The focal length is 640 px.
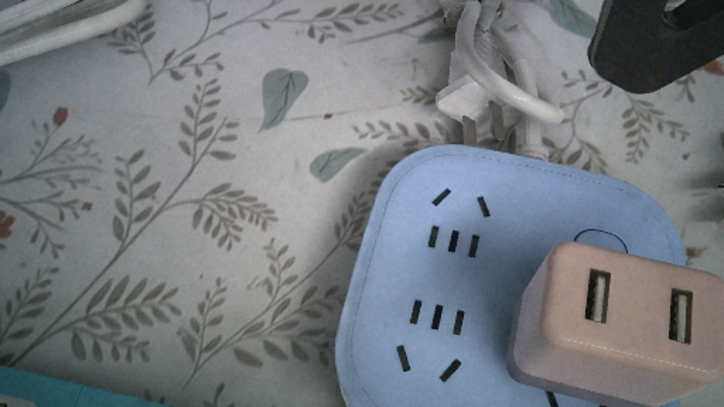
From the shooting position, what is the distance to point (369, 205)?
0.788 feet

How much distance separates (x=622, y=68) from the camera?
13.7 centimetres

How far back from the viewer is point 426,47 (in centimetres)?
27.3

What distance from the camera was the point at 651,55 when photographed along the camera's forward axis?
134 mm

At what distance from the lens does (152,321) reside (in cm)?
22.1

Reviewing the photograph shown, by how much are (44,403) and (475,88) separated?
0.169 m

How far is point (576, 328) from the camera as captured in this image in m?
0.140

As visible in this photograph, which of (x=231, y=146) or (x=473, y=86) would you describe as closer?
(x=473, y=86)

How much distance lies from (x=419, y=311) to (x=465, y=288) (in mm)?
16

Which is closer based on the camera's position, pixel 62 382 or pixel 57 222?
pixel 62 382

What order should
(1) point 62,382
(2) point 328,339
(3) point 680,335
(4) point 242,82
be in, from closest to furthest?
(3) point 680,335 → (1) point 62,382 → (2) point 328,339 → (4) point 242,82

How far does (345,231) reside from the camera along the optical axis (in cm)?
23.6

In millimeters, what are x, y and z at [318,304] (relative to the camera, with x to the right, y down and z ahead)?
(-15, 35, 223)

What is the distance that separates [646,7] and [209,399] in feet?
0.554

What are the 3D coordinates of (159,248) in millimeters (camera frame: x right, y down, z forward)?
(-74, 16, 234)

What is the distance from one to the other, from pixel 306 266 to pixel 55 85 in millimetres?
134

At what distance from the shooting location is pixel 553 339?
14.1 centimetres
